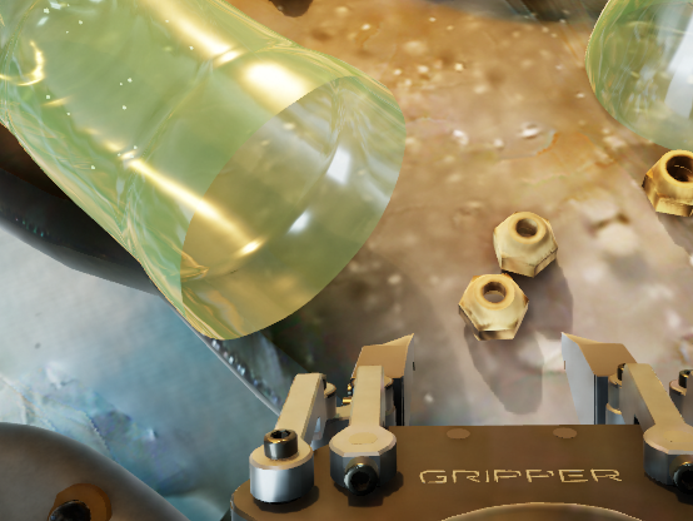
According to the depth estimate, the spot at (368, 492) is 11cm from the camera.
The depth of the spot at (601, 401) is 17cm.
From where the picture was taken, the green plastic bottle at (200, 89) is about 23cm away.
